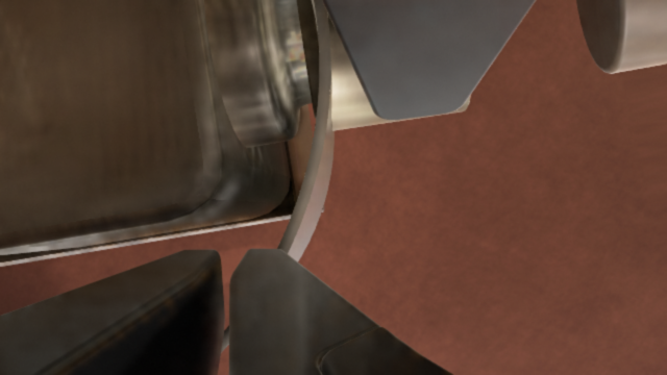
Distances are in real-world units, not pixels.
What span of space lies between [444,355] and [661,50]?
0.617m

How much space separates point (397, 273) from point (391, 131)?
0.130m

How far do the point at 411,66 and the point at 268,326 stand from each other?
4.4 cm

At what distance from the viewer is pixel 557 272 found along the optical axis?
2.405 ft

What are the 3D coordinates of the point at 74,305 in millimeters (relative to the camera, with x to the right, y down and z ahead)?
(-20, 9, 62)

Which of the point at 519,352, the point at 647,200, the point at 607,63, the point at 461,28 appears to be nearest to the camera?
the point at 461,28

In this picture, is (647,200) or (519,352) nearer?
(519,352)

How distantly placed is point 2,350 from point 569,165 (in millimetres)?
745

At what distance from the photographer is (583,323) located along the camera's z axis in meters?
0.729

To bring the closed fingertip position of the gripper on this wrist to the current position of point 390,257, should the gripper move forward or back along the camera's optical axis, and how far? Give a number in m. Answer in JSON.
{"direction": "forward", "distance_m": 0.618}

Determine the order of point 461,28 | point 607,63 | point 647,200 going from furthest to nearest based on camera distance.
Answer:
1. point 647,200
2. point 607,63
3. point 461,28

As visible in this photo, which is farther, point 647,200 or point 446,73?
point 647,200

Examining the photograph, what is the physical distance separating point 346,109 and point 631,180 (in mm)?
706

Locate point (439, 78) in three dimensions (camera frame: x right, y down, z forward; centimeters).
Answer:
(1.2, -1.3, 9.3)

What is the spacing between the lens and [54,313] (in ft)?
0.195

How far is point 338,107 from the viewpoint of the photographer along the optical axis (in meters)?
0.114

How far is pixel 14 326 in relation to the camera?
56 mm

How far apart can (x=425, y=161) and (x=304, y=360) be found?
68.9 centimetres

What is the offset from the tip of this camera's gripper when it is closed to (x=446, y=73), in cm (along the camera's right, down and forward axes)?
(2.4, -2.4, 0.0)

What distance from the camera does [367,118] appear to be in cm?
11.7

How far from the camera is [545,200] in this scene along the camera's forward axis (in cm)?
74.3

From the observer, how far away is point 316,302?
0.062 metres

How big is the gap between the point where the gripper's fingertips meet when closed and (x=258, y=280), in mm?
22

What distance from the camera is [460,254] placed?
72.1 centimetres

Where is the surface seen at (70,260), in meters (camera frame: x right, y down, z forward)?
(-0.220, 0.061, 0.665)

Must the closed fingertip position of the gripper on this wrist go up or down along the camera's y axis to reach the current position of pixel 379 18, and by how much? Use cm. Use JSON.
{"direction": "up", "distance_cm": 2.8}

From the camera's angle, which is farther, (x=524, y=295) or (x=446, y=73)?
(x=524, y=295)
